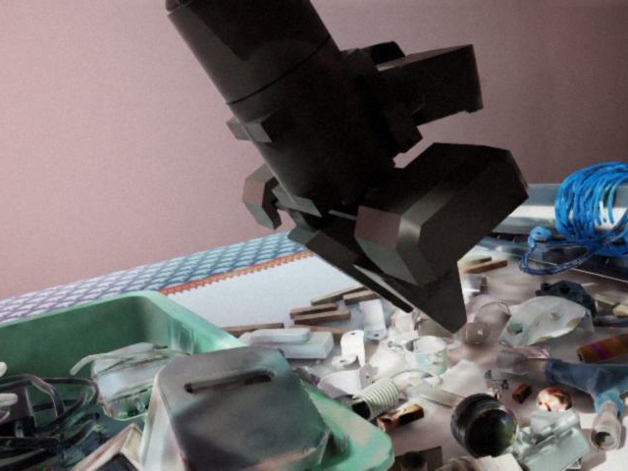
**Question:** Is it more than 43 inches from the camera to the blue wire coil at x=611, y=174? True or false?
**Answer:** false

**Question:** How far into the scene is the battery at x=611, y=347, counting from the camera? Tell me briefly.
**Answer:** I'd say 19.7 inches.

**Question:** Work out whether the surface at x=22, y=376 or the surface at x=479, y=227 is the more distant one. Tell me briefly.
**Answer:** The surface at x=22, y=376 is more distant.

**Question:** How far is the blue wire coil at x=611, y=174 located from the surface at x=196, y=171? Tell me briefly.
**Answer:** Just about 69.2 inches.

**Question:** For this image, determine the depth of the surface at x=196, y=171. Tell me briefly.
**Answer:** Maybe 89.4 inches.

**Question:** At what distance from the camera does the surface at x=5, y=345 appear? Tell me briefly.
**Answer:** Roughly 22.4 inches.

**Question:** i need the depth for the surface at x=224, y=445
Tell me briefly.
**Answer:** Its depth is about 11.9 inches.

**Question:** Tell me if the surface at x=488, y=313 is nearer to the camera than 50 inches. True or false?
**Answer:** true

